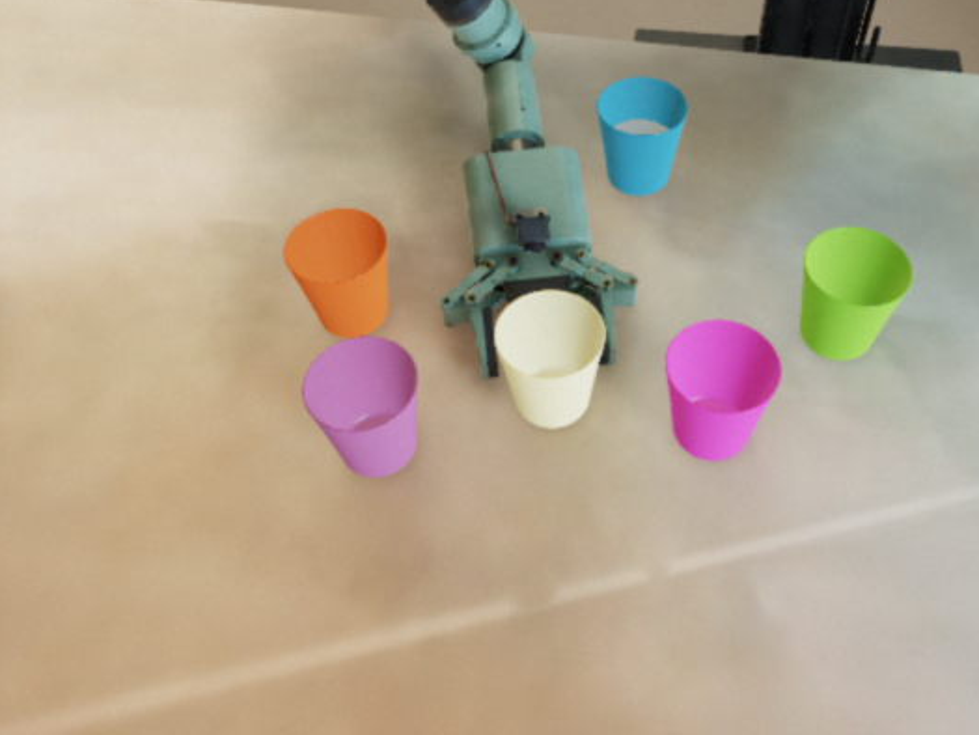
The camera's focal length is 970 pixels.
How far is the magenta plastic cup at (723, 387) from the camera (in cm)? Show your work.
Real span ~ 9.8 cm
Edge pixels: (723, 320), (723, 458)
Span in the image = 458 - 320 = 138 px
Depth = focal length * real span / span in the image = 970 * 9.8 / 138 = 68.9 cm
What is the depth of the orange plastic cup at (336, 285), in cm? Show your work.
Real span ~ 10.0 cm
Edge pixels: (334, 209), (338, 335)
Span in the image = sqrt((338 - 334)**2 + (335 - 209)**2) = 126 px
Depth = focal length * real span / span in the image = 970 * 10.0 / 126 = 77.0 cm
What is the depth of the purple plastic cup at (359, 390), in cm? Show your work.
Real span ~ 9.7 cm
Edge pixels: (359, 338), (359, 473)
Span in the image = 473 - 338 = 135 px
Depth = focal length * real span / span in the image = 970 * 9.7 / 135 = 69.7 cm
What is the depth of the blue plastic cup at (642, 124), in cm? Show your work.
Real span ~ 10.5 cm
Edge pixels: (642, 76), (642, 195)
Span in the image = 195 - 76 = 119 px
Depth = focal length * real span / span in the image = 970 * 10.5 / 119 = 85.6 cm
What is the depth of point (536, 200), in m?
0.785
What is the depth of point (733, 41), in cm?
161.8
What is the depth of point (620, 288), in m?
0.753
